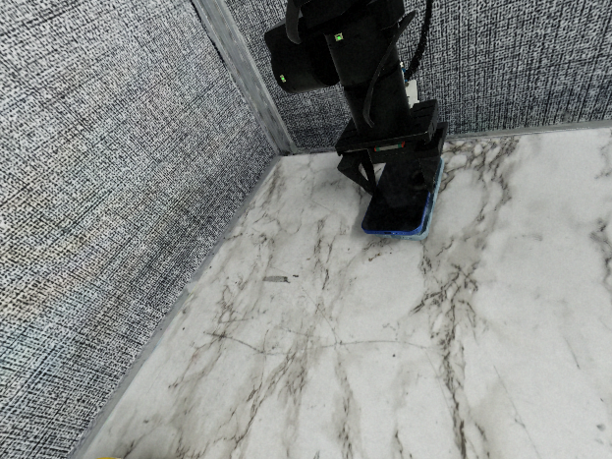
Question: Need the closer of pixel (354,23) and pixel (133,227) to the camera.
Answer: Pixel (354,23)

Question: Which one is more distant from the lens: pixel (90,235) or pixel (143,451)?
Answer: Pixel (90,235)

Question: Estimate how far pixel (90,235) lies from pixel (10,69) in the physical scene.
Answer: 202mm

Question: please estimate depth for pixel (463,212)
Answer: 353mm

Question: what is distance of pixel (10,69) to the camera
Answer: 301mm

